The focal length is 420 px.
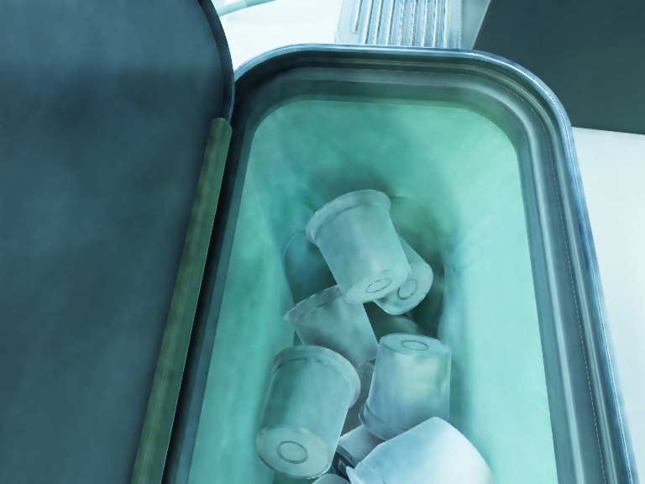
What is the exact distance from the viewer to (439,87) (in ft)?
0.511

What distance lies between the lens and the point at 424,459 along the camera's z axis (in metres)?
0.166

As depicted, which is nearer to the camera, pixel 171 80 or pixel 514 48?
pixel 171 80

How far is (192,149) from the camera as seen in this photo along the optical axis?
12.7 cm

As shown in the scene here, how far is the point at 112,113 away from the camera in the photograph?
10.1cm

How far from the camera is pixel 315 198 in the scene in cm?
25.2

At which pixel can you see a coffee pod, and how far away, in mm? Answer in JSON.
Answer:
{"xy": [299, 405], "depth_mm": 188}

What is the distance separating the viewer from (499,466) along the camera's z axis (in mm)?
161

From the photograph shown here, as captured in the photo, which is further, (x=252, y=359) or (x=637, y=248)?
(x=637, y=248)

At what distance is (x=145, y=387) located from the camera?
104 millimetres

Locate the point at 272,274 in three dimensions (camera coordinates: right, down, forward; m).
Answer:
(-0.024, 0.015, 0.198)

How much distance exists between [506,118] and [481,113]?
0.010m

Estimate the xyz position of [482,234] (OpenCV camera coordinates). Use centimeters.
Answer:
(7.8, -0.4, 20.5)

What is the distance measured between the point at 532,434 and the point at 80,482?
0.416 feet

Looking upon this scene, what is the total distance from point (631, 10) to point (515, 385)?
0.286m

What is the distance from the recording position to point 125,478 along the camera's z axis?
0.316 ft

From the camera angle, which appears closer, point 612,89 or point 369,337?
point 369,337

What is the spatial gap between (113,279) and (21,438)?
0.035 metres
